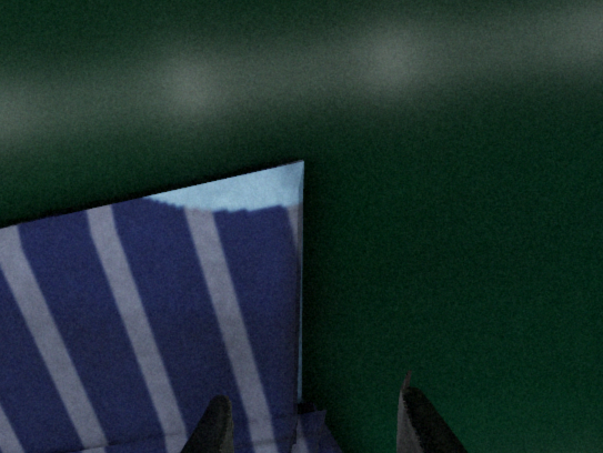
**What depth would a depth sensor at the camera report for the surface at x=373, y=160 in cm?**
12.2

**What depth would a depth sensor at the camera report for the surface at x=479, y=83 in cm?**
11.5

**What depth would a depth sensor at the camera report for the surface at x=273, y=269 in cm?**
12.2

